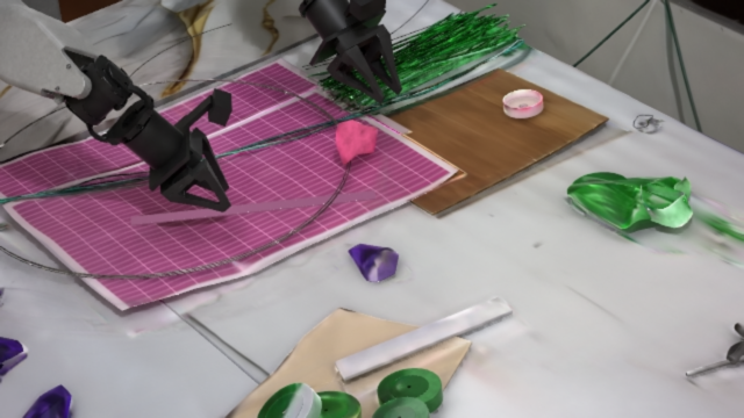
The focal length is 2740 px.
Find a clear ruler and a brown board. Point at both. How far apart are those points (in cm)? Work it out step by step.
Clear ruler: pixel (281, 204), depth ≈ 344.3 cm
Brown board: pixel (445, 117), depth ≈ 359.7 cm
Gap in the image plane ≈ 23.9 cm
Depth gap = 359.7 − 344.3 = 15.4 cm
Total distance = √(gap in the image plane² + depth gap²) = √(23.9² + 15.4²) = 28.4 cm
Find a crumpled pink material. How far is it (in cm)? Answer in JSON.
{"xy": [348, 141], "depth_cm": 349.3}
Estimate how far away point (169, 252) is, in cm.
337.8
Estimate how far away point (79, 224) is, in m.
3.448
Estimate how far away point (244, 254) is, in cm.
336.2
